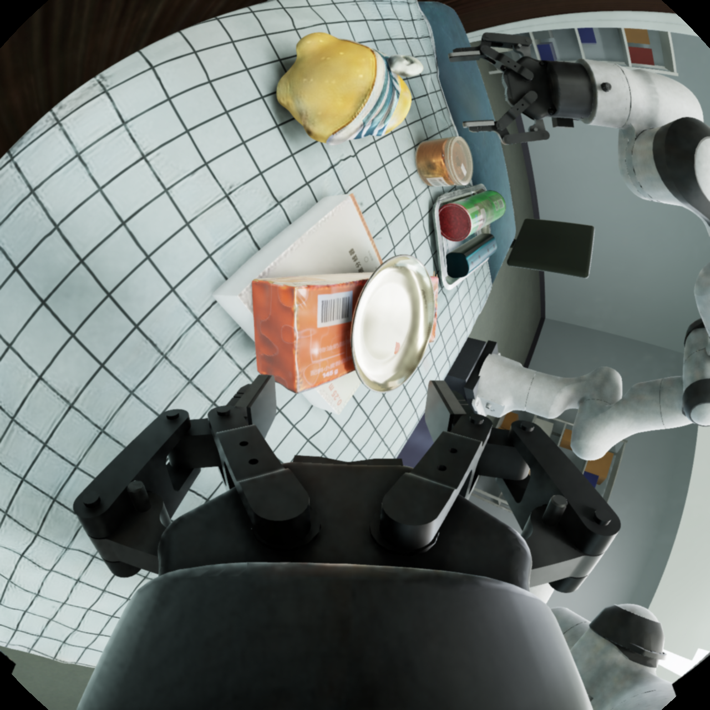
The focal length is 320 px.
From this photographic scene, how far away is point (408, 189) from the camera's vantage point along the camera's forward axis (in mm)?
450

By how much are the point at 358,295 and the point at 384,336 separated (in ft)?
0.192

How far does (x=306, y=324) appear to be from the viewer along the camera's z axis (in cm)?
24.6

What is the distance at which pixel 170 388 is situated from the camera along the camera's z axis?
26.8 centimetres

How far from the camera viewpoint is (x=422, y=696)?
14 millimetres

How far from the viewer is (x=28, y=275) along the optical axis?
0.150 metres

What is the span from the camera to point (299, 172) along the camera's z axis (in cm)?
31.2

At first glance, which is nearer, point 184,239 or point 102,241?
point 102,241

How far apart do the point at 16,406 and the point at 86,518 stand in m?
0.238

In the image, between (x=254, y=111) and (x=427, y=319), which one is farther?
(x=427, y=319)

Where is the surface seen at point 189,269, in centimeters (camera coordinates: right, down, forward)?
(-14.9, -7.7, 25.9)

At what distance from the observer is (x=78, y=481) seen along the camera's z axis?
206 millimetres

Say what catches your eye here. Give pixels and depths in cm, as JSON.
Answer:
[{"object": "white box", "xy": [309, 245], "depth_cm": 29.4}, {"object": "clear plastic jar", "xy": [427, 155], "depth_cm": 42.5}, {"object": "round metal plate", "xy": [376, 317], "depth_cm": 30.5}, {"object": "green can", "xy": [480, 208], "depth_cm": 50.5}, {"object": "yellow plush toy", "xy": [343, 104], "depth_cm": 22.9}]

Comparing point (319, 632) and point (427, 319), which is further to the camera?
point (427, 319)

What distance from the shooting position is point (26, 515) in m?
0.159

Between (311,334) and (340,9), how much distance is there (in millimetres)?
451

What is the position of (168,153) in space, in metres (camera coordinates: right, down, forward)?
(-0.161, -0.173, 0.208)

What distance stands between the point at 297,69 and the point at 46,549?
524 millimetres
